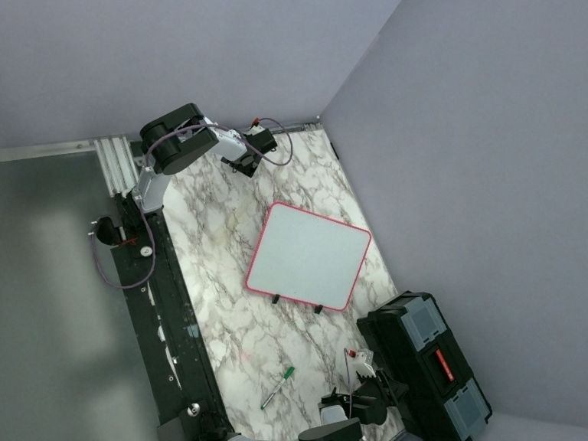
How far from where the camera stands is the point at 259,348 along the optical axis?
96.8 centimetres

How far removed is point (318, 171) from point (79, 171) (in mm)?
786

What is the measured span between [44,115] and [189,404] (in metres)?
0.817

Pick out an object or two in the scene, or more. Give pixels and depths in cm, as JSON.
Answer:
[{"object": "whiteboard", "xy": [298, 241], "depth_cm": 100.4}]

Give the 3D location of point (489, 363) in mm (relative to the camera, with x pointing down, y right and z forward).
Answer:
(433, 593, 999)

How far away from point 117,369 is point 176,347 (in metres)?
0.141

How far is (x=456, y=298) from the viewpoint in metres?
1.041

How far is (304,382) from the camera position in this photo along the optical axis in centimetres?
98.6

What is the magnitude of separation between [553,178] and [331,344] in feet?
2.459

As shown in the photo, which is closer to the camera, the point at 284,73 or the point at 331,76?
the point at 284,73

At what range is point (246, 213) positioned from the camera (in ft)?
3.608

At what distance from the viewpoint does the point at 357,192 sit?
1.304 meters

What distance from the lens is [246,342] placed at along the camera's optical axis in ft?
3.146

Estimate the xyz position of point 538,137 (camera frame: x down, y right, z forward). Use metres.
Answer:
(-0.190, 0.560, 0.754)

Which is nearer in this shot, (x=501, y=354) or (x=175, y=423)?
(x=175, y=423)

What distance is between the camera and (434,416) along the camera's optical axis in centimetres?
93.1

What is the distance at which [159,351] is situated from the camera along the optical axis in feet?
2.828

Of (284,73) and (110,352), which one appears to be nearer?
(110,352)
